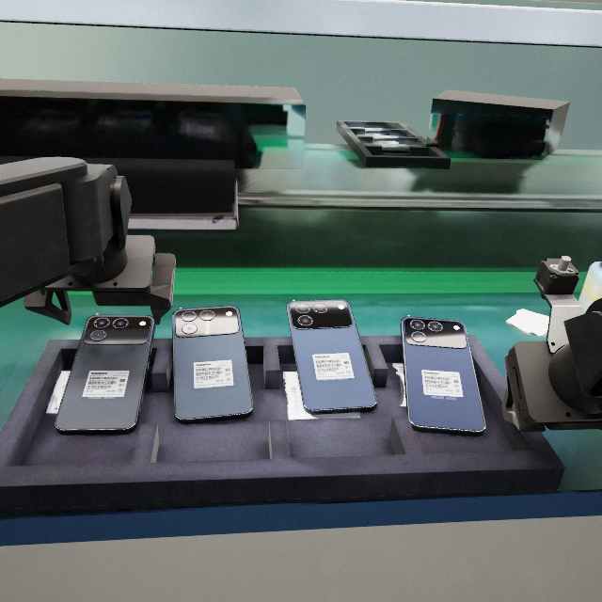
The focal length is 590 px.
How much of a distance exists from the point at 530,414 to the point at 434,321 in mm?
249

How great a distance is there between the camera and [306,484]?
1.600ft

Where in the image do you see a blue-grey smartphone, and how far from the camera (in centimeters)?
[344, 365], 63.3 centimeters

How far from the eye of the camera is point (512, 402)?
0.54 meters

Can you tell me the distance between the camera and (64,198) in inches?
16.29

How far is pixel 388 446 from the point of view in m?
0.56

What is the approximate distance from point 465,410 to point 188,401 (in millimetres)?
276

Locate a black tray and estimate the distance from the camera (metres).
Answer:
(439, 158), 1.504 metres

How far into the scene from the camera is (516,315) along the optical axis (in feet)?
2.65

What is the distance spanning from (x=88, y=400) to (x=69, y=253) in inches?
7.87

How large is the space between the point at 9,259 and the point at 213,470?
23.2 centimetres

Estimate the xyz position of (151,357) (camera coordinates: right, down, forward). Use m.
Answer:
(-0.165, 0.063, 0.652)

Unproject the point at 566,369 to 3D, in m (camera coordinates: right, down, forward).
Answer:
(0.198, 0.051, 0.440)

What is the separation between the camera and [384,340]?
2.227 ft

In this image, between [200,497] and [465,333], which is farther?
[465,333]

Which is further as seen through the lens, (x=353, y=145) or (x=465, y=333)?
(x=353, y=145)

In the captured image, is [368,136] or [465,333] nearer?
[465,333]

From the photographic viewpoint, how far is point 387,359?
0.68m

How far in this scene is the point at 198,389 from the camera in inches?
23.44

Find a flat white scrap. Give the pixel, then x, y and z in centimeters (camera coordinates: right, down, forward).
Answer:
(541, 324), at (32.1, 3.2, 78.7)
